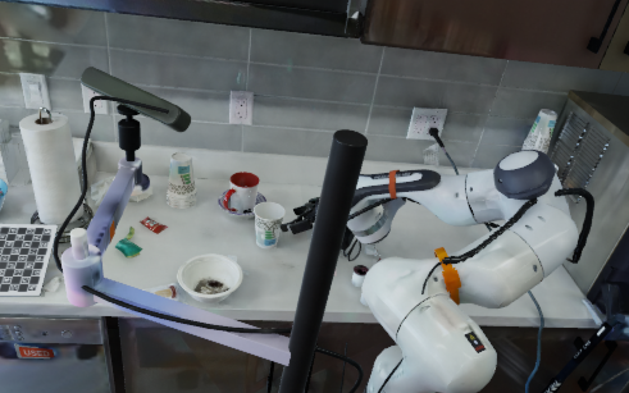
Question: Tell me how far into the scene the paper cup seen at 264,210 sits, measured from the camera. [feet] Leave out the unit.
Answer: 5

Question: Does the white bowl seen at 206,272 lie beyond 9 feet of the camera? Yes or no?
Answer: No

Question: Looking at this photo, would you say the surface at 96,8 is nearer to the camera than the surface at 578,348? Yes or no?
Answer: Yes

